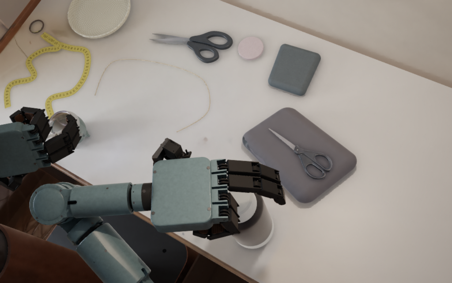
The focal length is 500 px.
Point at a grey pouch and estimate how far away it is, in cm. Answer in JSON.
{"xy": [344, 161], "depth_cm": 108.1}
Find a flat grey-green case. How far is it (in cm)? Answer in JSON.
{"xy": [288, 75], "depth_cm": 121.1}
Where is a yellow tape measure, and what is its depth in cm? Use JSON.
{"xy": [62, 95], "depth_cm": 134.3}
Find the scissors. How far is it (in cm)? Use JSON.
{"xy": [310, 155], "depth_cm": 109.1}
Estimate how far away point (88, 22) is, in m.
1.415
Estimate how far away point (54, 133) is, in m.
1.156
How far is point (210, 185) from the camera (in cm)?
73.8
